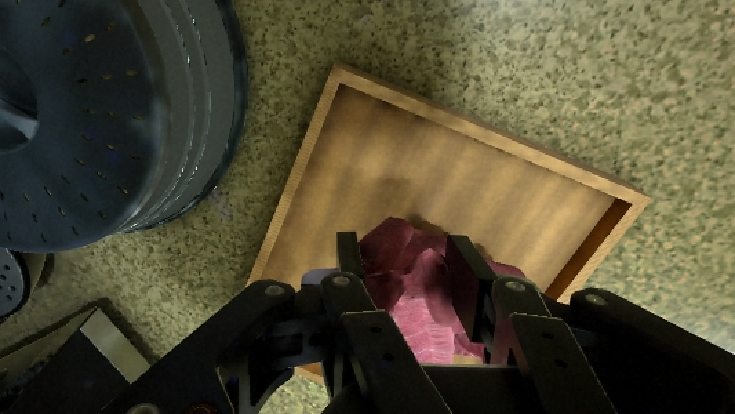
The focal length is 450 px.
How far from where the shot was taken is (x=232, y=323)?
0.102 meters

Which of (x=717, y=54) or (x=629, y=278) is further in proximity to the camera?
(x=629, y=278)

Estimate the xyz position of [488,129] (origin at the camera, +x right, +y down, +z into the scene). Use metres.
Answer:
(0.075, -0.050, 0.298)

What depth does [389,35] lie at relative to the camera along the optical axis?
0.292m

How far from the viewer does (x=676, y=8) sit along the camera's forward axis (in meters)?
0.287

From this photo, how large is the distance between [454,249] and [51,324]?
42.3 cm

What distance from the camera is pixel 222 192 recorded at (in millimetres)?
342

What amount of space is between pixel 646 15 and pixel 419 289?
24.0cm

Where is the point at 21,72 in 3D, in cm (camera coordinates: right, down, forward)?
(-19.7, -7.6, 23.0)

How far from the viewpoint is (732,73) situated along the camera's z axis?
0.303 meters

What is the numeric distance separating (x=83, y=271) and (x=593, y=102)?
1.387 ft

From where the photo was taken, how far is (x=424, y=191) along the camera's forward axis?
33.1 centimetres

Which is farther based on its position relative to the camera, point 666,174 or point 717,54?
point 666,174

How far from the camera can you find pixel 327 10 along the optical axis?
28.5 cm

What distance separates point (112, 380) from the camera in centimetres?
34.7

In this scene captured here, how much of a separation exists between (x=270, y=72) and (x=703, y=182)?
30.2cm

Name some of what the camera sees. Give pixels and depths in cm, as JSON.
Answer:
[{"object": "wooden tray wall", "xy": [593, 177], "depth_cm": 30.7}]

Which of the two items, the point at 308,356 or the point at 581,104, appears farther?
the point at 581,104
